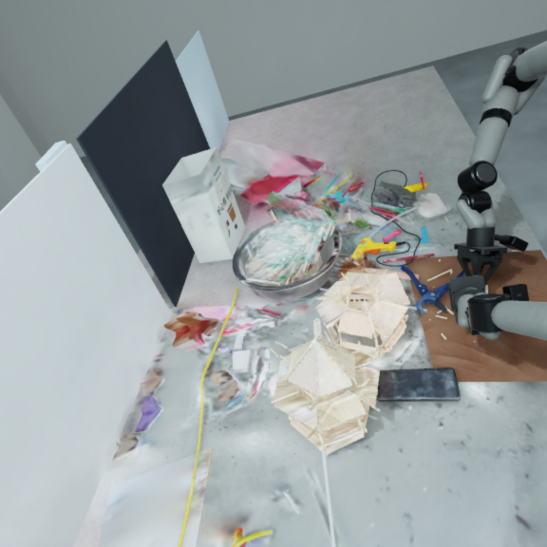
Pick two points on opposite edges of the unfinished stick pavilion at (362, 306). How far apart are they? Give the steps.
Actual size ≈ 20.4 cm
Endpoints: (324, 292), (405, 322)
Apparent size = √((405 − 324)² + (322 − 292)²) = 86 px
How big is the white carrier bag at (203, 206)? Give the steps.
Actual size ≈ 38.1 cm
Endpoints: (186, 156), (223, 260)
Apparent size = √((223 − 186)² + (260 − 156)²) = 110 px
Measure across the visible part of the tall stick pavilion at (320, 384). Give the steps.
Actual size ≈ 21.2 cm
Endpoints: (280, 361), (368, 413)
Apparent size = √((368 − 280)² + (413 − 361)²) = 102 px
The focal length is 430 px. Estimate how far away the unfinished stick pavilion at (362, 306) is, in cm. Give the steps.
Depth = focal length × actual size / apparent size = 430 × 20.4 / 86 = 102.0 cm
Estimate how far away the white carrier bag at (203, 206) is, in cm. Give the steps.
Depth = focal length × actual size / apparent size = 430 × 38.1 / 110 = 148.9 cm
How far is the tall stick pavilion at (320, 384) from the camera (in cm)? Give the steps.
Depth = focal length × actual size / apparent size = 430 × 21.2 / 102 = 89.4 cm
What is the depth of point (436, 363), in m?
0.981
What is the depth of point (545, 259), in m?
1.092
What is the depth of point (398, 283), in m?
1.054
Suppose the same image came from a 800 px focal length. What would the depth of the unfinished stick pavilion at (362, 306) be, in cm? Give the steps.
Depth = focal length × actual size / apparent size = 800 × 20.4 / 86 = 189.8 cm
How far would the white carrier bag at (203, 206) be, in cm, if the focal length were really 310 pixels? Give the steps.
Depth = focal length × actual size / apparent size = 310 × 38.1 / 110 = 107.4 cm
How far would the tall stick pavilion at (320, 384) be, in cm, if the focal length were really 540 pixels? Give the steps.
Depth = focal length × actual size / apparent size = 540 × 21.2 / 102 = 112.2 cm
